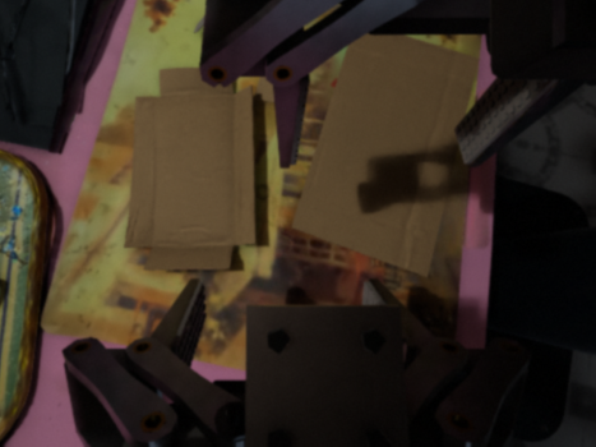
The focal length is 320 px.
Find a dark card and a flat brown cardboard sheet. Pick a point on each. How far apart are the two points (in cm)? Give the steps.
Dark card: pixel (37, 72), depth: about 28.4 cm
Flat brown cardboard sheet: pixel (379, 84), depth: about 29.3 cm
Difference across the image: about 30.2 cm
Depth difference = 29.3 - 28.4 = 0.9 cm
Distance = sqrt(difference across the image^2 + depth difference^2) = sqrt(30.2^2 + 0.9^2) = 30.2 cm
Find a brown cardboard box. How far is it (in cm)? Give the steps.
Position in the image: (188, 208)
Edges: (190, 68), (190, 269)
Size in pixels = 269 - 68 = 201 px
Physical size: about 17.4 cm
Depth = focal length * physical size / size in pixels = 320 * 17.4 / 201 = 27.7 cm
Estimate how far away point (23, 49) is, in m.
0.29
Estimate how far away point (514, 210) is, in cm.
72.6
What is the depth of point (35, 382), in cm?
25.6
